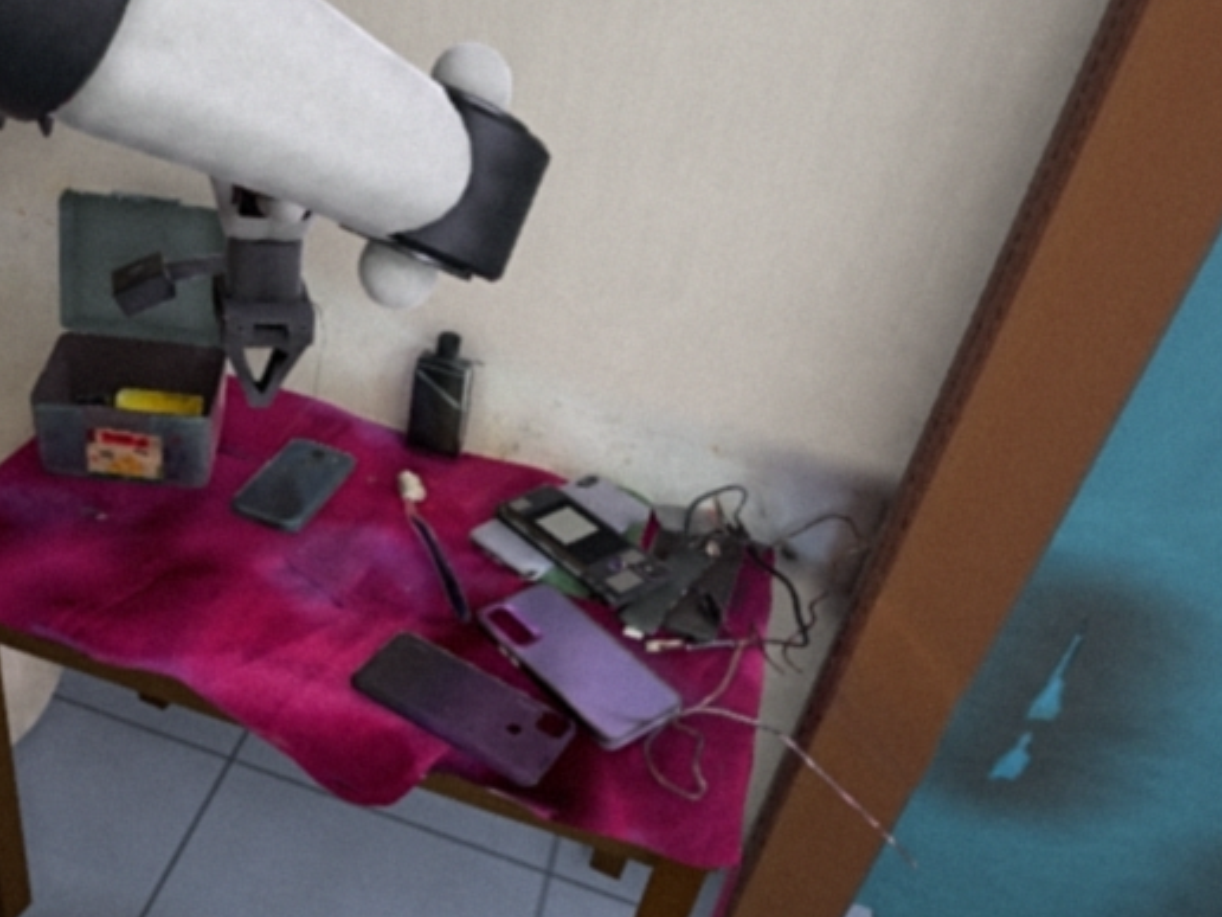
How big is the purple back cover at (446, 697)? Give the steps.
True size ≈ 15.6 cm
Endpoints: (371, 655), (555, 758)
Apparent size = √((555 - 371)² + (758 - 655)²) = 211 px
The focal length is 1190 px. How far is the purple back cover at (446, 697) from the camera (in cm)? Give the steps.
Depth = focal length × true size / apparent size = 1190 × 15.6 / 211 = 88.0 cm
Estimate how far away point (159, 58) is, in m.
0.350
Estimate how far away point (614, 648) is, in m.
0.923
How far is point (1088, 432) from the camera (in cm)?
80.7
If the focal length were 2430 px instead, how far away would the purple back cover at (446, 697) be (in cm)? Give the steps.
Depth = focal length × true size / apparent size = 2430 × 15.6 / 211 = 179.7 cm
